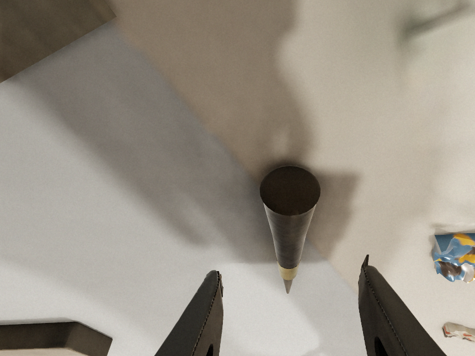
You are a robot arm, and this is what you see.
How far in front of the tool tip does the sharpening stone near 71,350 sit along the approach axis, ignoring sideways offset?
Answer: That'd be 4.0 centimetres.
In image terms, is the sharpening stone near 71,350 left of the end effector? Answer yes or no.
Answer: Yes
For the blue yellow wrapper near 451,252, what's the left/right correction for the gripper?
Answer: Best guess: 7.2 centimetres right.
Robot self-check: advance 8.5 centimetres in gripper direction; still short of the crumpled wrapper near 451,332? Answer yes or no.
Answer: No
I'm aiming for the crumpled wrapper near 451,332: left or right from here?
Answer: Right!
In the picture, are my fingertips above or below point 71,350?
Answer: In the picture, the fingertips are above point 71,350.
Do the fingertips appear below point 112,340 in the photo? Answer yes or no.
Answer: No.
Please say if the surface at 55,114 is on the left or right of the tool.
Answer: Hmm, left.
